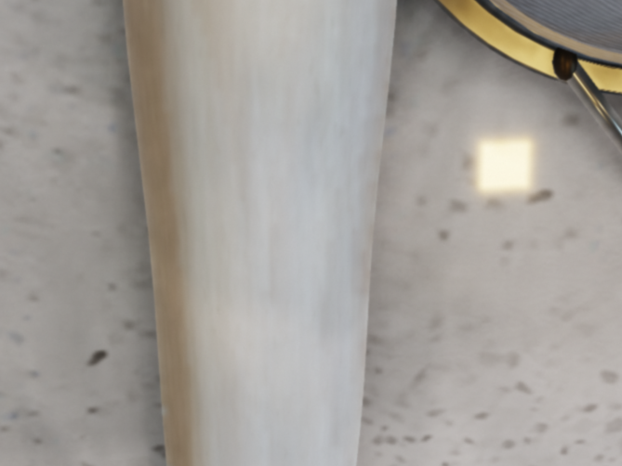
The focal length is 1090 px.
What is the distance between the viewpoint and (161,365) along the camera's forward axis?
16.5 centimetres

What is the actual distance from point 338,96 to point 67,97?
5.6 centimetres

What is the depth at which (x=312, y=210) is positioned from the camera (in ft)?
0.469

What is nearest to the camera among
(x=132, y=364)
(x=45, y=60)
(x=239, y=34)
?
(x=239, y=34)

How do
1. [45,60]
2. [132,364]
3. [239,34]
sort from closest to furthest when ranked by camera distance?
[239,34] → [45,60] → [132,364]

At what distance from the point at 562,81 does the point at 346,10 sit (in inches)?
1.94

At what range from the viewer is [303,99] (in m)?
0.135

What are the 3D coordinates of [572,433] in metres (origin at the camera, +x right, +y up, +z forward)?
(0.049, -0.038, 0.207)

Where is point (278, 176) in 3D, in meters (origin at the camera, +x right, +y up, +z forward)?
(-0.004, 0.007, 0.139)

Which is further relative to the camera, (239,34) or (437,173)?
(437,173)

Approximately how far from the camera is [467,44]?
174 millimetres

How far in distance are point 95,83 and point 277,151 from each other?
49 millimetres

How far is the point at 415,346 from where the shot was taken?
7.76 inches

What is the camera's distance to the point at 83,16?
169 millimetres

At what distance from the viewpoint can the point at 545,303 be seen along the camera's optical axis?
0.194 metres

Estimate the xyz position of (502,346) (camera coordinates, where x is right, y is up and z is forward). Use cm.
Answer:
(3.4, -2.1, 19.8)

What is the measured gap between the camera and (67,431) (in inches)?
7.94

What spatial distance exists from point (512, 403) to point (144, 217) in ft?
0.251

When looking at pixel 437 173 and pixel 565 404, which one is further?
pixel 565 404

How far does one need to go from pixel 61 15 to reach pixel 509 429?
0.110 metres

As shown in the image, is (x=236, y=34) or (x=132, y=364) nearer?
(x=236, y=34)

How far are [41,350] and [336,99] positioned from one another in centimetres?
8.5

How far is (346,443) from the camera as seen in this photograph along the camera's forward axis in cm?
16.8
